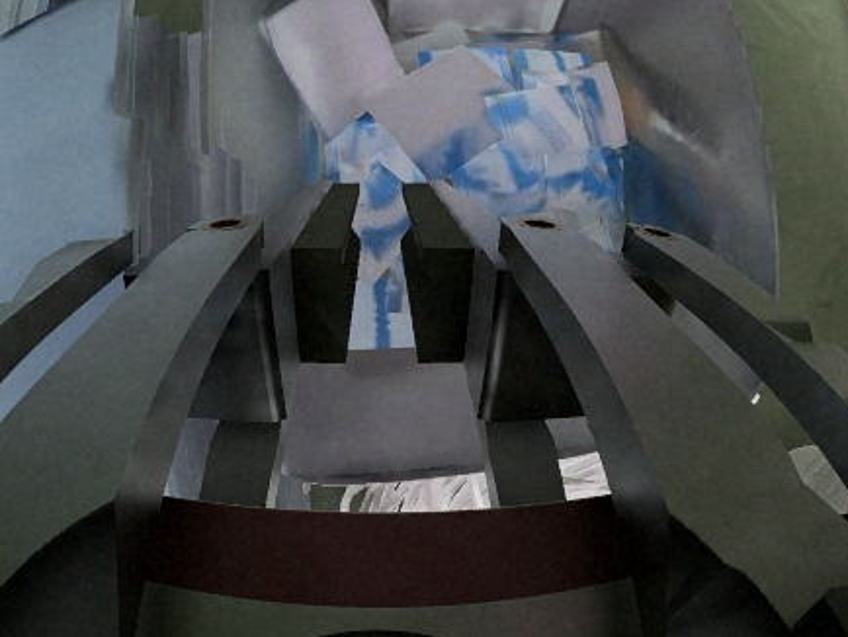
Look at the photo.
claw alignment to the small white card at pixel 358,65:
0.01m left and 0.04m up
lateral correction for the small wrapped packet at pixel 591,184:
0.07m right
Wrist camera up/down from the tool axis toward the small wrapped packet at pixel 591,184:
Up
